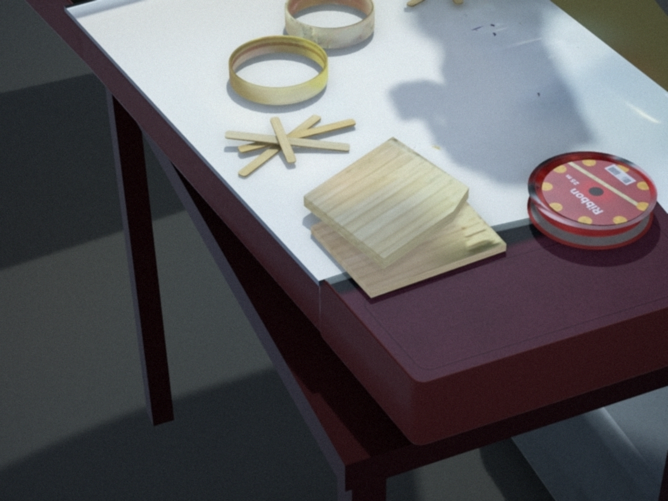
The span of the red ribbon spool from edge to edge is 11cm.
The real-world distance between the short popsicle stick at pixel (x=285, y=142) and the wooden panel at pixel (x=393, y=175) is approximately 11cm.
